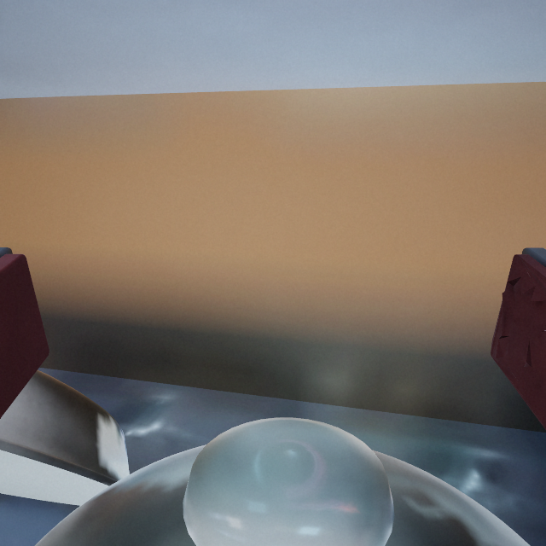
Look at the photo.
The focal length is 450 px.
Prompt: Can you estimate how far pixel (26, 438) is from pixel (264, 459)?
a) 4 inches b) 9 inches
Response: a)

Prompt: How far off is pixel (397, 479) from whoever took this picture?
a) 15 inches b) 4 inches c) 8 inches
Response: b)

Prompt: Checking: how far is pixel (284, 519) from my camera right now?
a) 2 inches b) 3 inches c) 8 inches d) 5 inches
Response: b)

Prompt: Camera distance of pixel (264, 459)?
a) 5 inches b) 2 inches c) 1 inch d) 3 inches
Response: d)

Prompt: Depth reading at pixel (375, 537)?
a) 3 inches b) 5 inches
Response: a)

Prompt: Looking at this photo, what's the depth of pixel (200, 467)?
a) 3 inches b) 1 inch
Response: a)

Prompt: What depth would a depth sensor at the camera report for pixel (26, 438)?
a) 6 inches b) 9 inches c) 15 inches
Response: a)

